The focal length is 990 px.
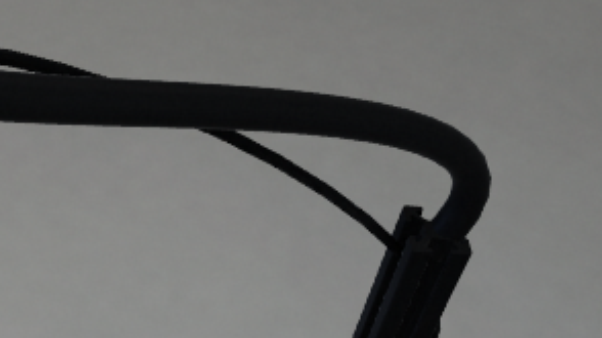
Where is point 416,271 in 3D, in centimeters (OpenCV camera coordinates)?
(3.8, 3.4, 33.8)

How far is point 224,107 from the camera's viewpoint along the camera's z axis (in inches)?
9.94

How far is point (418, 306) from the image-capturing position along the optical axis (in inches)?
14.26

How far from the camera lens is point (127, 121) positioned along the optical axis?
239 mm

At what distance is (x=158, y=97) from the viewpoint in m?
0.242

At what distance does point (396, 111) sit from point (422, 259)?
65mm

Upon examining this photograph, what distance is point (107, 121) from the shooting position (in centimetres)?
23.6

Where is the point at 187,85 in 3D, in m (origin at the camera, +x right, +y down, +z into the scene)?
(-0.029, -0.021, 0.249)

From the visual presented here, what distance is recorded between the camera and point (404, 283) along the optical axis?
1.122 ft

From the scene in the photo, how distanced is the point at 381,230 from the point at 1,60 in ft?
0.495

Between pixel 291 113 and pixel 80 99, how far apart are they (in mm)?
61

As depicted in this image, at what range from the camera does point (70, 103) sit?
227 millimetres

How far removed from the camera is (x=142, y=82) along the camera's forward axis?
0.793 ft

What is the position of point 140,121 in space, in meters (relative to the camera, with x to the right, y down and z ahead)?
(-0.039, -0.012, 0.241)

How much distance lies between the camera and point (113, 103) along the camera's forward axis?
23.4 centimetres

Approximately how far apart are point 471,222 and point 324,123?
84mm

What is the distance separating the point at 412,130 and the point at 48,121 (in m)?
0.110

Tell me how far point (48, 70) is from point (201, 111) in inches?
1.59
